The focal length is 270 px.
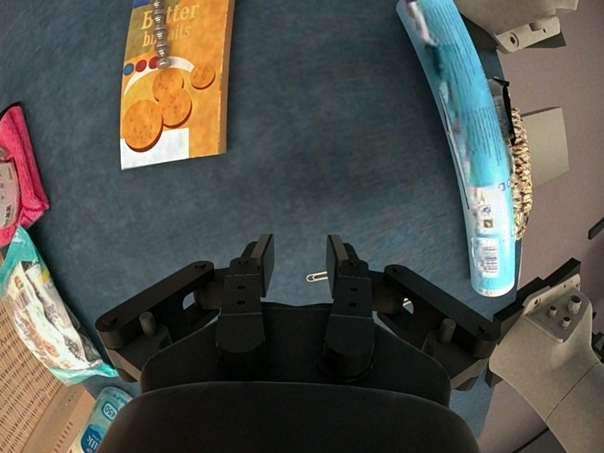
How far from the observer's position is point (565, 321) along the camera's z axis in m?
0.213

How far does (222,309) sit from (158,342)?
2.6 centimetres

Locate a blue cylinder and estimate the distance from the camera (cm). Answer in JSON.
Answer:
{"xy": [484, 227], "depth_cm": 20.3}

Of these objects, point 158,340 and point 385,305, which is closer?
point 158,340

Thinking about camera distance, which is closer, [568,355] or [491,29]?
[491,29]

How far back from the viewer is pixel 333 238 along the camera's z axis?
14.9cm

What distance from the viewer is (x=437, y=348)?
0.234 feet

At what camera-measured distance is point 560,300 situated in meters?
0.260

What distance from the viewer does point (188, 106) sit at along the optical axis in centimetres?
17.6

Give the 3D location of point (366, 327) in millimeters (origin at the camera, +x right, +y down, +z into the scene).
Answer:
(16, 26, 63)

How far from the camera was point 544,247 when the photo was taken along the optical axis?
3.771ft

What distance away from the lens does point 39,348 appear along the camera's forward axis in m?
0.216

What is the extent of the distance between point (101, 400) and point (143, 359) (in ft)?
1.291

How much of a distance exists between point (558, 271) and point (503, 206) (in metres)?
0.265

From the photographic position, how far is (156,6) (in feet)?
0.457

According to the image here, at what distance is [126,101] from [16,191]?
194 mm

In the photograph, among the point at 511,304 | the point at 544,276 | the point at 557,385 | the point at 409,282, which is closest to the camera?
the point at 409,282

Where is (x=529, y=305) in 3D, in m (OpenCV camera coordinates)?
(0.319, 0.111, 0.266)
